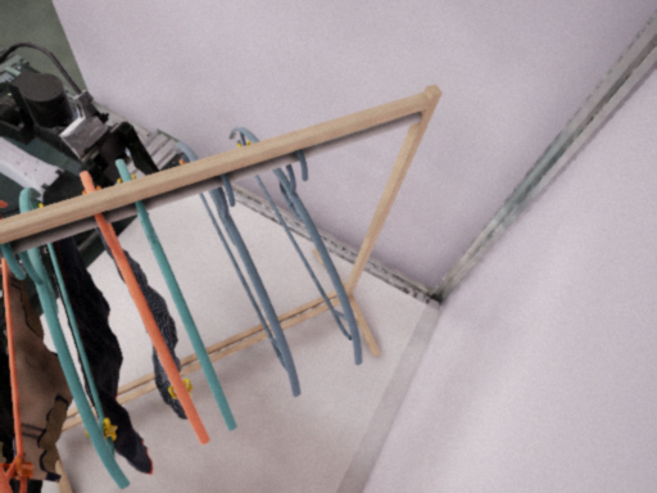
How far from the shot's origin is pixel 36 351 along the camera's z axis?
0.615m

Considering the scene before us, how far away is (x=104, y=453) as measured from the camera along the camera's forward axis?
0.431 m

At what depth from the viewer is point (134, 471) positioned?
81.6 cm

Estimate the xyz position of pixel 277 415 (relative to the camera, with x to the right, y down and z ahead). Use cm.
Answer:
(-9.7, 32.4, 89.5)

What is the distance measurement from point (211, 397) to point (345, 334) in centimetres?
45.7

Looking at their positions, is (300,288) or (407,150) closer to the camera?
(407,150)

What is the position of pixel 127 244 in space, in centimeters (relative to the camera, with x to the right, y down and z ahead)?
(-44.3, -0.4, 102.8)

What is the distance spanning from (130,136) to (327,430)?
630 millimetres

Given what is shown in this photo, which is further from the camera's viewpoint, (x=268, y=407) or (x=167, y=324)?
(x=268, y=407)

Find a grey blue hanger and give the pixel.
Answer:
(234, 235)

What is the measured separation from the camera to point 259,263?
3.441ft

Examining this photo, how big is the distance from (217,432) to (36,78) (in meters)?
0.654

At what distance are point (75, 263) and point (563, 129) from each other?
69.2cm

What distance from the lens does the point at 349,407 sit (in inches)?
36.23

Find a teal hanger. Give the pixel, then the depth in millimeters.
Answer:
(40, 275), 456 millimeters

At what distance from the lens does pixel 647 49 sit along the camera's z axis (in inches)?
20.12

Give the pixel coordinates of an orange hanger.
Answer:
(9, 329)

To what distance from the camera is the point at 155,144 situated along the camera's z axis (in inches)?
46.17

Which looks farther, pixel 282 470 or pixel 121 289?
pixel 121 289

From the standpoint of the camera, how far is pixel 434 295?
1089 millimetres

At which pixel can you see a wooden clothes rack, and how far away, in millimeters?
[25, 233], 383 millimeters
